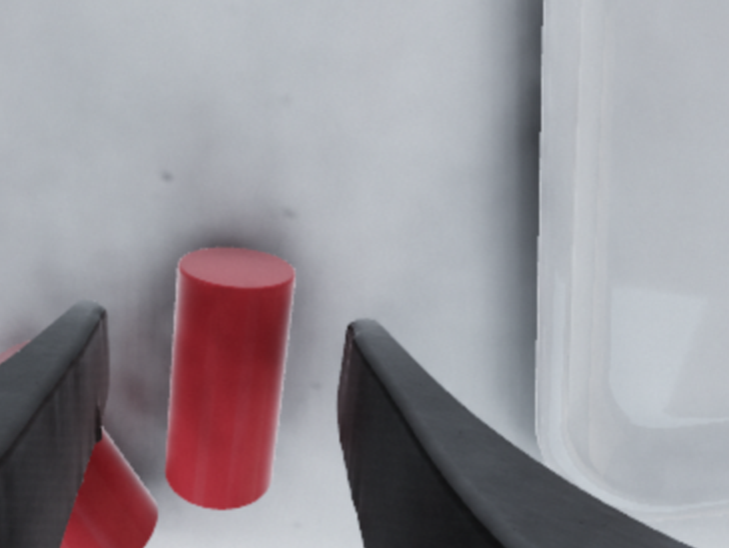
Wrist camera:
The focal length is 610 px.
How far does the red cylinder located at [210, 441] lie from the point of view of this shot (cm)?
~12.1 cm
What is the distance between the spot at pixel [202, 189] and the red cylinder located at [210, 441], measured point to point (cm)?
~5.2 cm
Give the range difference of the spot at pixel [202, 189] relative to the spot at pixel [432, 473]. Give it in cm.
~5.1 cm
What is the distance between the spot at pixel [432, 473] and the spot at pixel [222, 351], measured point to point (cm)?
~5.2 cm
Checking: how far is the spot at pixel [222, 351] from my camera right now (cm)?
~11.5 cm
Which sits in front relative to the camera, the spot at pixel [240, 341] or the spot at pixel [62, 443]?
the spot at pixel [62, 443]
